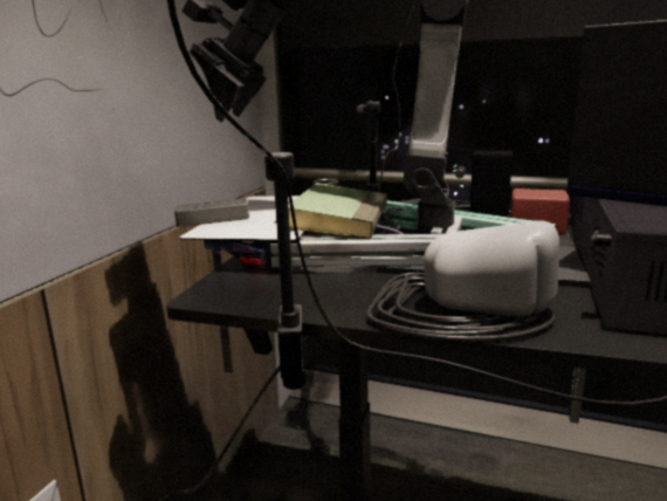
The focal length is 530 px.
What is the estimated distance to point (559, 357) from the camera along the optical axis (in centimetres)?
58.1

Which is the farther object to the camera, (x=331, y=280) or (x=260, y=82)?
(x=260, y=82)

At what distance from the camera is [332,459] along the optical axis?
5.937 ft

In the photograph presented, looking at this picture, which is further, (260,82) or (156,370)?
(156,370)

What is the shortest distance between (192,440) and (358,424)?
695mm

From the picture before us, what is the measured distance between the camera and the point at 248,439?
184.1 centimetres

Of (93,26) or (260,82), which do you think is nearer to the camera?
(260,82)

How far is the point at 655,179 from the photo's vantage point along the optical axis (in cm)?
67.3

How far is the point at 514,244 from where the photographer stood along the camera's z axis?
23.59 inches

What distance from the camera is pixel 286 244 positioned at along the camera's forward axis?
604 millimetres

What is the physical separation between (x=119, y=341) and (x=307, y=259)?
1.958 feet

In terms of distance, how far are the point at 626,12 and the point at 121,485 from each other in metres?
1.784

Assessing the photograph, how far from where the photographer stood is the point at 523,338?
606 mm

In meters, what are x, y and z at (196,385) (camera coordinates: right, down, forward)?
(-0.389, 0.382, 1.487)

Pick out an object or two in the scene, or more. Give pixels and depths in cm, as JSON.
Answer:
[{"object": "black box", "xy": [487, 200], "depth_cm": 95.5}, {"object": "grey rectangular block", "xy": [241, 207], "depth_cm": 91.5}, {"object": "light green hardcover book", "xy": [321, 215], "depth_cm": 81.7}, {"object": "dark cable coil", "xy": [473, 329], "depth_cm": 60.3}, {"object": "white case", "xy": [460, 273], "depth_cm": 62.4}]

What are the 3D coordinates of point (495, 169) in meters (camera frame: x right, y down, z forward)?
(0.287, -0.144, 0.933)

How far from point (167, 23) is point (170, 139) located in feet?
0.878

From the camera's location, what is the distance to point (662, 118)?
2.133ft
